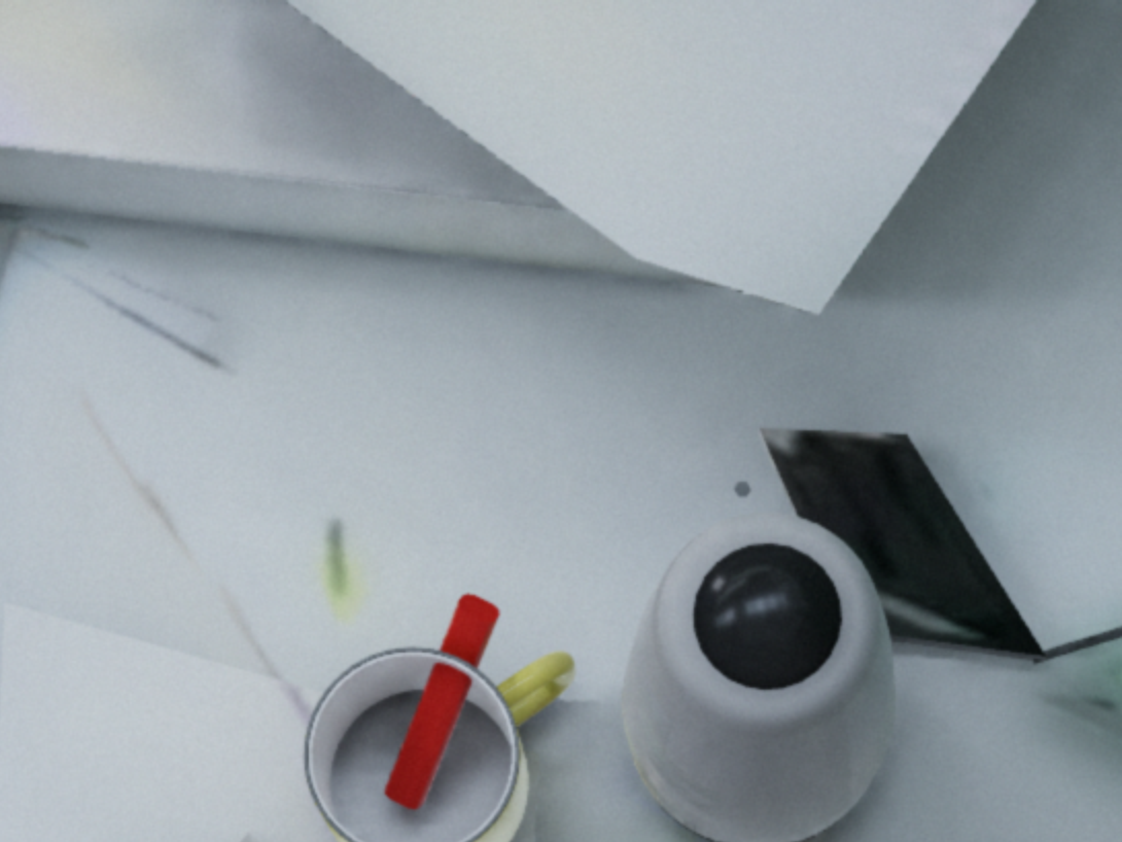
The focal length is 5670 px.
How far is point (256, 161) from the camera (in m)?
2.166
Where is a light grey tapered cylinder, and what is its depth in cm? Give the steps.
Location: (803, 670)
Endpoints: (624, 681), (895, 681)
Apparent size = 895 - 624 = 271 px
Actual size: about 10.2 cm
Distance = focal length * actual size / apparent size = 5670 * 10.2 / 271 = 213.4 cm
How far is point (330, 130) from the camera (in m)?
2.166
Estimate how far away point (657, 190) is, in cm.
201.1
